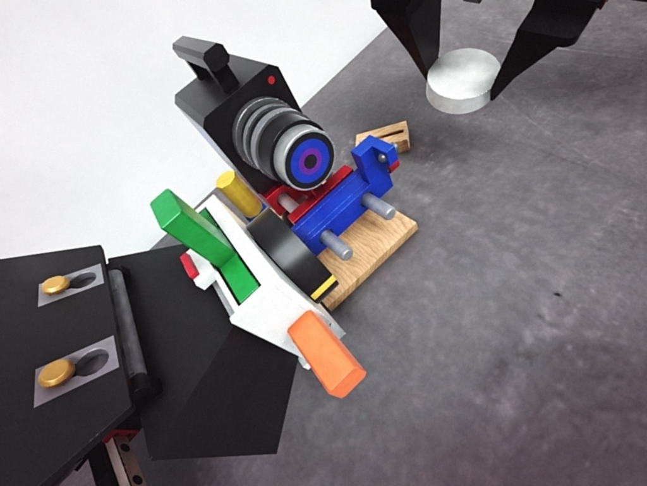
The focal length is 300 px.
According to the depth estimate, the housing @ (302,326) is six inches from the camera.
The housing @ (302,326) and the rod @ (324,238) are five inches apart.
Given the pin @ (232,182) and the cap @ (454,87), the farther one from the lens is the cap.
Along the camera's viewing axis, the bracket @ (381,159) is nine inches out.
